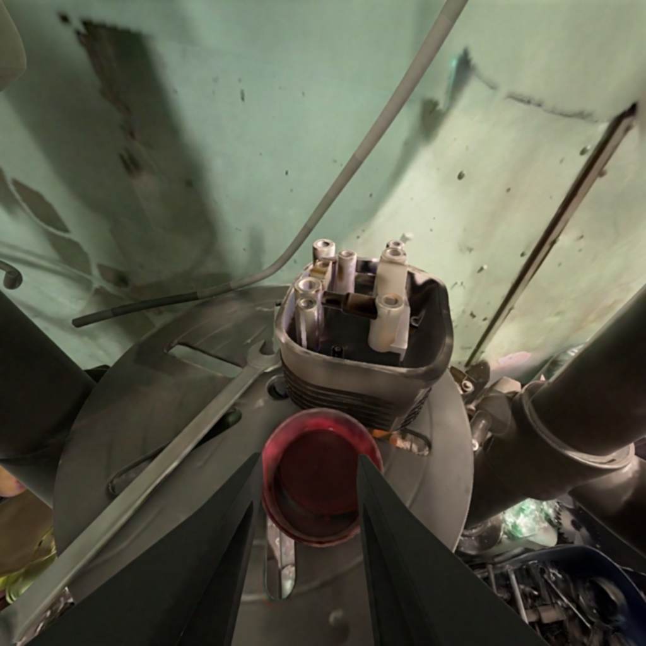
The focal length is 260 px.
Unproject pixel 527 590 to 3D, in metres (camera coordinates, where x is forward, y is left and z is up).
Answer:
(0.427, -0.332, -0.433)

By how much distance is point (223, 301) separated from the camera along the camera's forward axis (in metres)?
0.280

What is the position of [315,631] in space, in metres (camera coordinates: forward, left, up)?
(0.114, 0.003, -0.134)

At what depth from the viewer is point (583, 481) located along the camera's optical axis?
0.909 feet

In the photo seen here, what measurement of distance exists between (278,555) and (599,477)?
52.1 cm

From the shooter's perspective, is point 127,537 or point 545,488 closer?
point 127,537

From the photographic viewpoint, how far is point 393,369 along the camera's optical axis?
13.4cm

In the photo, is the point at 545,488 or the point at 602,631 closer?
the point at 545,488

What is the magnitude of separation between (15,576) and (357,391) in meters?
0.722

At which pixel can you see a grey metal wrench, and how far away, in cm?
(142,487), 14.7 cm

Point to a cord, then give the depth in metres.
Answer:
[423,53], 0.136 metres

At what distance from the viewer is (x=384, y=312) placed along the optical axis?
143 millimetres

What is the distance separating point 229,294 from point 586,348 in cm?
35.5

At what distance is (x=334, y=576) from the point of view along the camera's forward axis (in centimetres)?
12.7

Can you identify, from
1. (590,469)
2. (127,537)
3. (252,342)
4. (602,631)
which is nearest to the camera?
(127,537)

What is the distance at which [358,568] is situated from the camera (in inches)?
5.09

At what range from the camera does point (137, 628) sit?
0.038 m

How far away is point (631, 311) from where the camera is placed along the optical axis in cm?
20.7

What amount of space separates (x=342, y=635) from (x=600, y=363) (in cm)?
27.6
